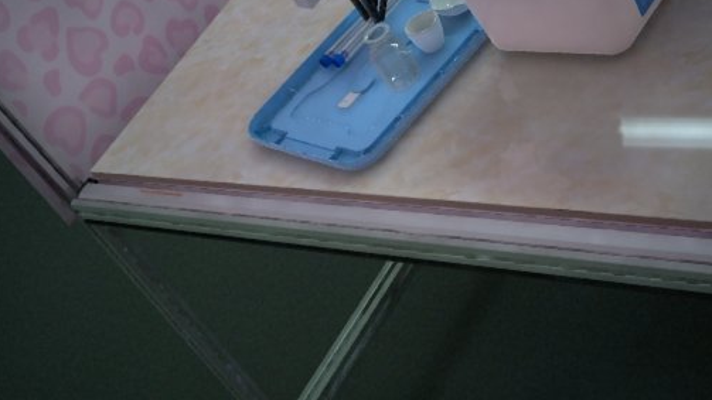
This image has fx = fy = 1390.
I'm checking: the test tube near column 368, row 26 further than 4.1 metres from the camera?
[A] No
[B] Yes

A

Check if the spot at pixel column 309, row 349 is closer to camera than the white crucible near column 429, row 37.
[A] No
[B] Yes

A

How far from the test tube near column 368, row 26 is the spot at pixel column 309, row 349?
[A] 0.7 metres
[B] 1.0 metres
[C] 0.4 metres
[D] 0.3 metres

B

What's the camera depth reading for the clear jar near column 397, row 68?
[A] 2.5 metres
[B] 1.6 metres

B

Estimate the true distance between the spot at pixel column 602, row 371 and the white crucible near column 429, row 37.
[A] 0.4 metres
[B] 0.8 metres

B

